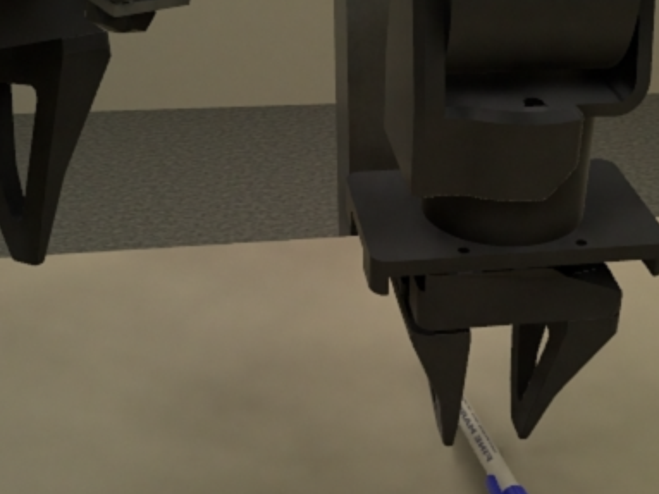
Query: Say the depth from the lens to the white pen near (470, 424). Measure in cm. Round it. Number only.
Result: 47
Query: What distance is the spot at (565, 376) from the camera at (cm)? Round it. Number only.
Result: 42
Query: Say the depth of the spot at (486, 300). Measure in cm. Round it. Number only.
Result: 39
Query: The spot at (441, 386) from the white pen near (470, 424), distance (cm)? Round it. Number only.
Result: 6
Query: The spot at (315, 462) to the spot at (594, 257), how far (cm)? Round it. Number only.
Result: 15
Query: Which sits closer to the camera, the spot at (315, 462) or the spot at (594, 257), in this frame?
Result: spot at (594, 257)
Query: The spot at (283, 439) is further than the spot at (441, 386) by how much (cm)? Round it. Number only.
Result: 7
